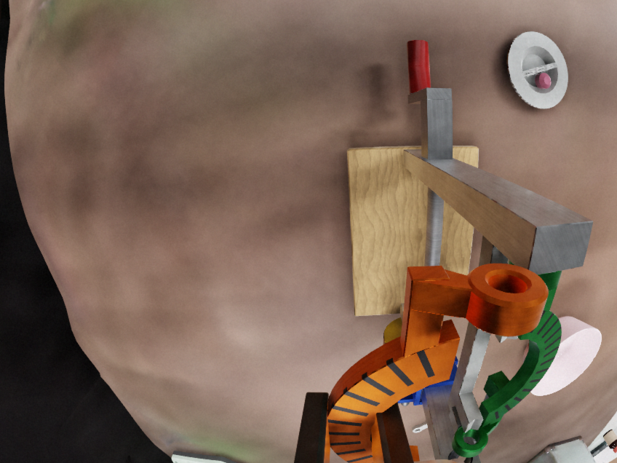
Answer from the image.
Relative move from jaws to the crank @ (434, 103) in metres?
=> 0.051 meters to the right, then 0.122 meters up, then 0.089 meters forward
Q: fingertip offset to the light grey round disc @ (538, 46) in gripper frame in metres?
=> 0.177 meters to the right, then 0.206 meters up, then 0.137 meters forward
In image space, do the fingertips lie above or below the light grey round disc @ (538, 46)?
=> below
